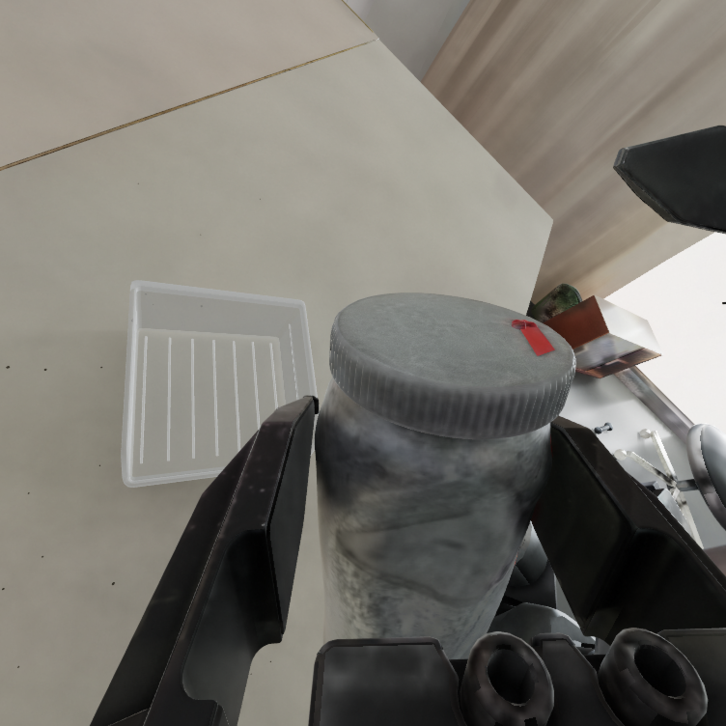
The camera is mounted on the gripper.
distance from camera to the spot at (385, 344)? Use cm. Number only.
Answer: 7.0
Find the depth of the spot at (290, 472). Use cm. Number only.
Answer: 7.2
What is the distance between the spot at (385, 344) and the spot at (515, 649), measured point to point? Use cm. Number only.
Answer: 5.0
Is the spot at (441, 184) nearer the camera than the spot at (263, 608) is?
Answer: No.
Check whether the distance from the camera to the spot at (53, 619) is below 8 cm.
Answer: No.
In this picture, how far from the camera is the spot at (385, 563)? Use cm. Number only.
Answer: 8.3
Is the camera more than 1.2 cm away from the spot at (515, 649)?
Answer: Yes.
